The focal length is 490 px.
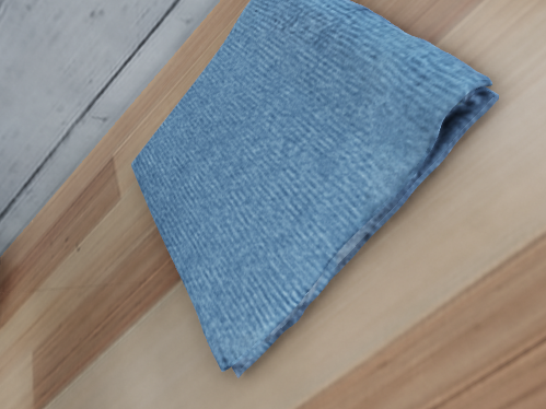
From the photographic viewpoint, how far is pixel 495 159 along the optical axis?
0.11m

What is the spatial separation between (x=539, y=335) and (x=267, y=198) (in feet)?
0.26

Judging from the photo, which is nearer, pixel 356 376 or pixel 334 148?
pixel 356 376

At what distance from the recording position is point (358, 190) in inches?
4.96

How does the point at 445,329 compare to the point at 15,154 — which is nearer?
the point at 445,329

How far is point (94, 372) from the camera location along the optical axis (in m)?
0.18

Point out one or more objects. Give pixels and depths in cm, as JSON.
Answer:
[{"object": "blue folded cloth", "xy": [248, 155], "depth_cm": 15.9}]

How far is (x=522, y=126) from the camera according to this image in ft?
0.36

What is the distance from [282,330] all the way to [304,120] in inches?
2.42

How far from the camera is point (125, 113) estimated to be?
23.9 centimetres

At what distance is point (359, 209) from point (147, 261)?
0.09 metres

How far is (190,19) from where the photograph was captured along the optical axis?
21.8cm

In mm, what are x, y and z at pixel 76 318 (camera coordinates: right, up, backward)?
(-81, -47, -204)

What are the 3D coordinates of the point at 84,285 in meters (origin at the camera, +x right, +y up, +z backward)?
(-0.079, -0.034, -0.209)

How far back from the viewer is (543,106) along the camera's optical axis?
0.351ft

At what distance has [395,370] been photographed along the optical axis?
0.356ft

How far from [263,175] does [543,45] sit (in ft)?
0.27
